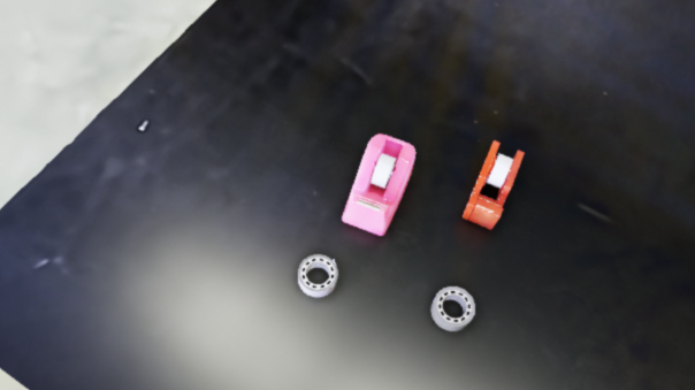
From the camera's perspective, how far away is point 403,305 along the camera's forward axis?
66.5cm

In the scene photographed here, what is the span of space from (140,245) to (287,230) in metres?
0.15

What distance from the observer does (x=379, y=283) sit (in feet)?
2.21

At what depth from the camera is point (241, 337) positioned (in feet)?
2.10

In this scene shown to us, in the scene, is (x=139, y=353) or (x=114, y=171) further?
(x=114, y=171)

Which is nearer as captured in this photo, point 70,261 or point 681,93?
point 70,261

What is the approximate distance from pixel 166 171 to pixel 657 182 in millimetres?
567

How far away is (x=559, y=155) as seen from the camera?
765mm

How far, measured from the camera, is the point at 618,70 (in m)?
0.83

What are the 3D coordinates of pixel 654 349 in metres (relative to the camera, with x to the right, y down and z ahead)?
(0.315, 0.158, 0.660)

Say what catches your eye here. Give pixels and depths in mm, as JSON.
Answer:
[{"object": "tape roll", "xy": [448, 291], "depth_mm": 658}, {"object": "orange tape dispenser", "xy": [491, 214], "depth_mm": 683}, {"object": "pink tape dispenser", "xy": [379, 201], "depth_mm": 687}]

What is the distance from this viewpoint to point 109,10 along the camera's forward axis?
5.940 ft

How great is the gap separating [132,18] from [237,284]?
136.6 cm

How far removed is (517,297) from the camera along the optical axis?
0.68 meters

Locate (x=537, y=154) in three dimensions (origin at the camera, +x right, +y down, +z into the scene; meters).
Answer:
(0.225, -0.048, 0.764)

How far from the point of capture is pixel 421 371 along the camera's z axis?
0.64m

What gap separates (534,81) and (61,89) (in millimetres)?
1308
